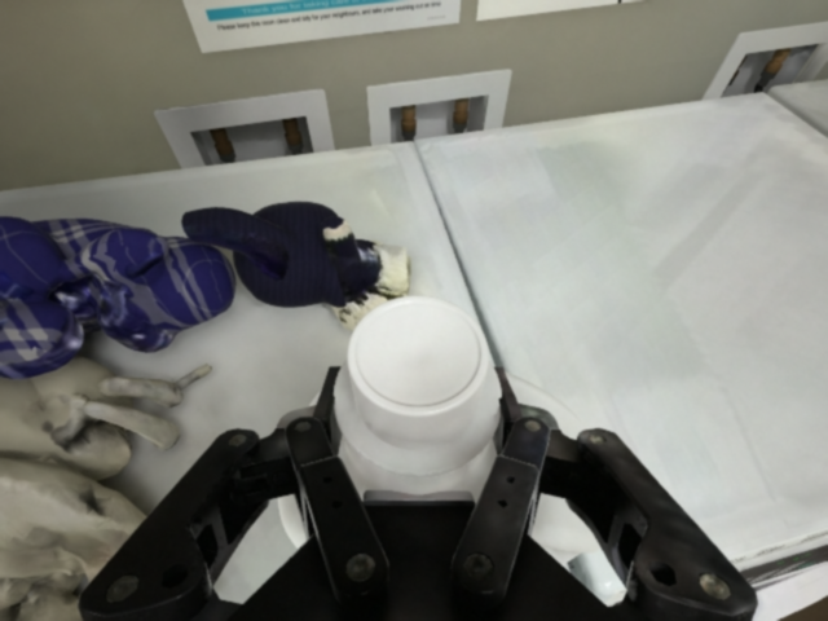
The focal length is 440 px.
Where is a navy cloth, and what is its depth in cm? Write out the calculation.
Position in the image: (280, 241)
Endpoints: (182, 218), (408, 290)
Apparent size = √((408 - 182)² + (290 - 218)²) = 237 px
Real size ≈ 24.9 cm
Depth = focal length × real size / apparent size = 440 × 24.9 / 237 = 46.2 cm
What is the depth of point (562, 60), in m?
0.82
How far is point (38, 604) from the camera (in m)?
0.32
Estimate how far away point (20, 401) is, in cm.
35.9
